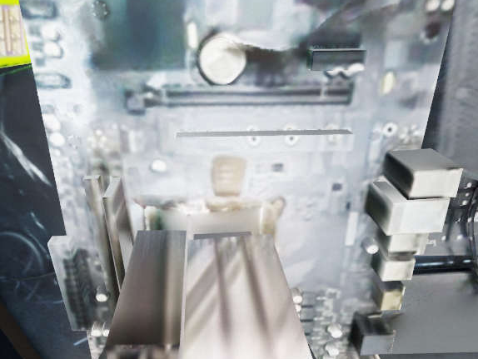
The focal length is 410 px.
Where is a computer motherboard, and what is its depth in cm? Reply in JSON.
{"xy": [220, 109], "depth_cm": 20.5}
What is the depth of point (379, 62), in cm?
19.7
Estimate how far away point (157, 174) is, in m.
0.220
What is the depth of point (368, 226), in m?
0.239
